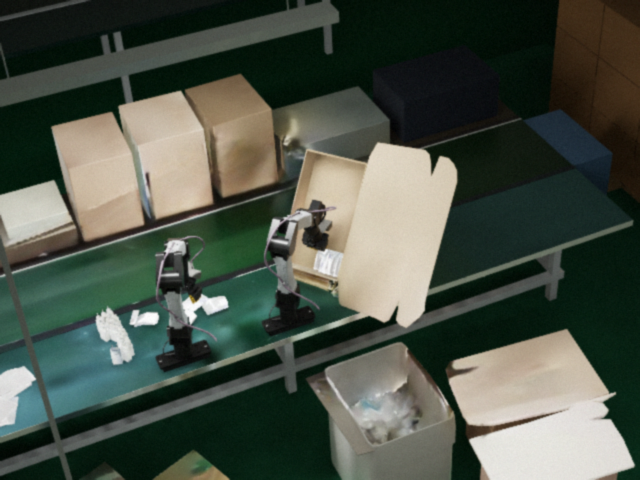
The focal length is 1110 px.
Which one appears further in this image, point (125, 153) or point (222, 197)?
point (222, 197)

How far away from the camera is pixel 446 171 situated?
411.2 centimetres

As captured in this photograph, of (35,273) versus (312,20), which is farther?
(35,273)

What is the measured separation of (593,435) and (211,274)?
5.280ft

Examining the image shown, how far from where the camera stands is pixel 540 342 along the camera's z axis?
451.7 cm

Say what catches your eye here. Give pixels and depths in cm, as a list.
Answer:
- lined waste bin (373,432): 433.5 cm

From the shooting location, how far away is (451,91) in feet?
16.683

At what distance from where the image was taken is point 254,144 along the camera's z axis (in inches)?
188.32

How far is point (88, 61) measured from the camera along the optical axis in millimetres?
3411

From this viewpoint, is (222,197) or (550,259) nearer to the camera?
(222,197)

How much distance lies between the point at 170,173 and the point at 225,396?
3.271 feet

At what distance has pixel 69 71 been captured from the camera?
3369mm

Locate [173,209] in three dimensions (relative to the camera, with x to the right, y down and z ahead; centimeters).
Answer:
(-63.2, -13.2, 479.0)

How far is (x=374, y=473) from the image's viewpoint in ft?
13.543

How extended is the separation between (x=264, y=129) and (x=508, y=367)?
143.5 centimetres

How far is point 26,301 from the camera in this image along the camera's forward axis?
440.7cm

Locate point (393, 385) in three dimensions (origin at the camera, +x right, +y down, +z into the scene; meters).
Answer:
(0.297, 0.589, 4.490)

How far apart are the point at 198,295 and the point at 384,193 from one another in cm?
80.5
